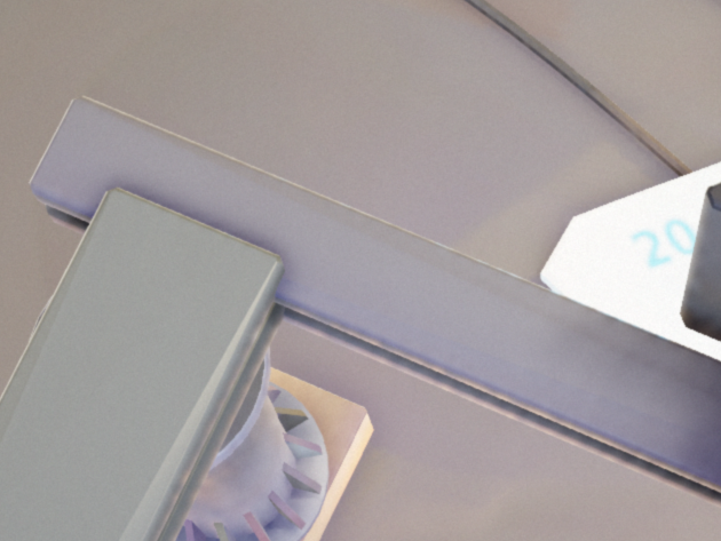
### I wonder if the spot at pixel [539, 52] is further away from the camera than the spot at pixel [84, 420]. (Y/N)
Y

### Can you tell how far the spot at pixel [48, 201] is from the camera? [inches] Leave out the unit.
14.9

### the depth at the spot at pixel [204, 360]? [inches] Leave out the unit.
14.2

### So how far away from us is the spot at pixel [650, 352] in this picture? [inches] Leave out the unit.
14.1

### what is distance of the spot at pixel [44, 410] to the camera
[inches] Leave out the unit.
14.2

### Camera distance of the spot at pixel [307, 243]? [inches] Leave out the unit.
14.5

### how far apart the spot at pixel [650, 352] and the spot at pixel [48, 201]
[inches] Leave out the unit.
4.4

